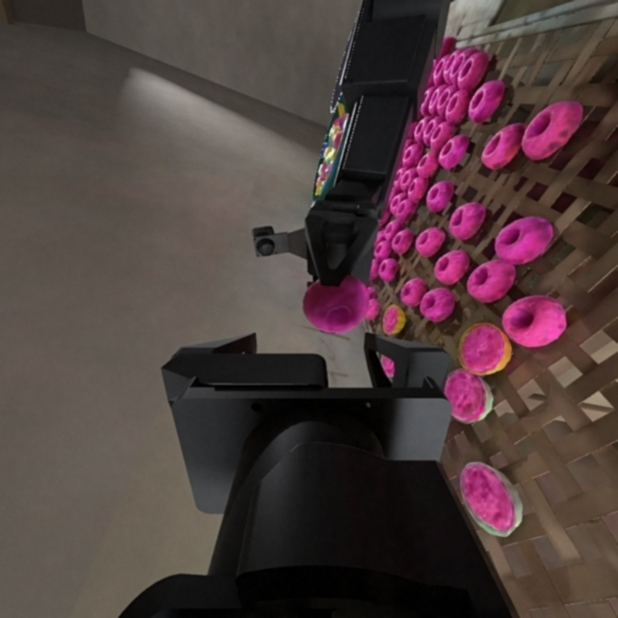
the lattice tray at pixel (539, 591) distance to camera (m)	0.241
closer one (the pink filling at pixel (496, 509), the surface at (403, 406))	surface at (403, 406)
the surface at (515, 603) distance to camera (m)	0.256
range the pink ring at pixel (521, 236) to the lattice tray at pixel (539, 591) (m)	0.357
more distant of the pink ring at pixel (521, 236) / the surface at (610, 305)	pink ring at pixel (521, 236)
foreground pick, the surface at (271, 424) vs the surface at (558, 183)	surface at (271, 424)
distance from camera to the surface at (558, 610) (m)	0.225
